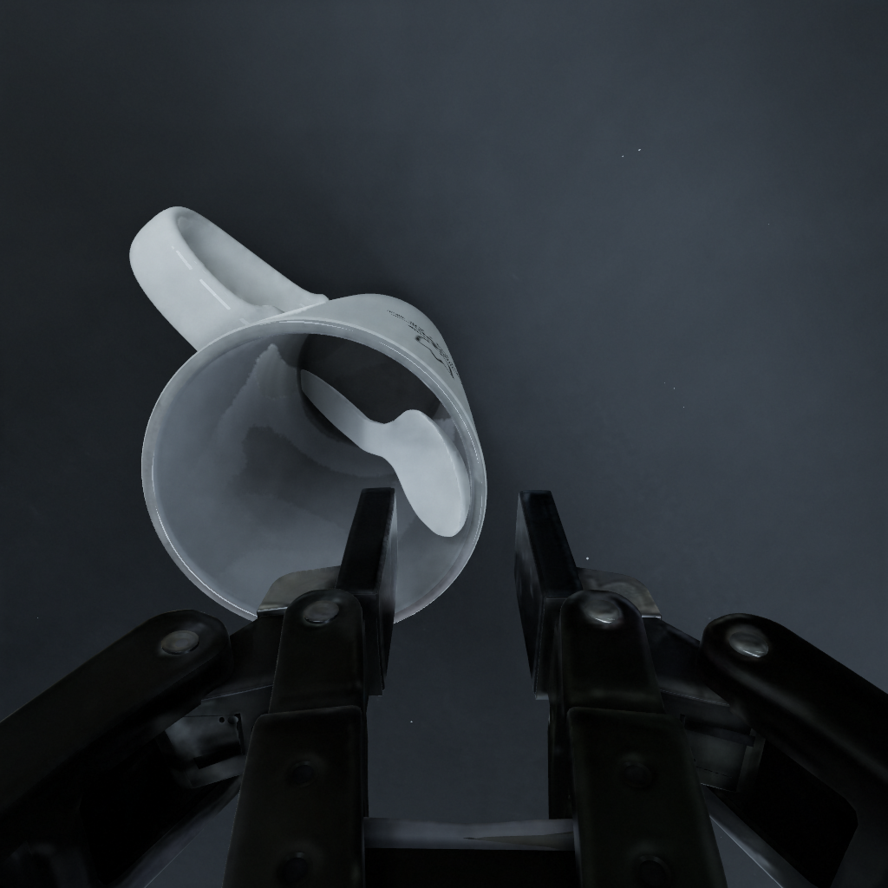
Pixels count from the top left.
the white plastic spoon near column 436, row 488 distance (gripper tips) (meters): 0.040
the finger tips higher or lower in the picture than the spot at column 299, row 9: lower
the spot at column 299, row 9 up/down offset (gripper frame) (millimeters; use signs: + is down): -128
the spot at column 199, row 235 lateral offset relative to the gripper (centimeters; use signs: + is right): -7.5
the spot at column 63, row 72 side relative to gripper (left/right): left
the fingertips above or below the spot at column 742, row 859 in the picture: above
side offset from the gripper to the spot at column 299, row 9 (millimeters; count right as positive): -55
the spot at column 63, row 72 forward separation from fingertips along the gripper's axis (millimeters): 152
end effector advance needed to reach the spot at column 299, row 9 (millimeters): 153
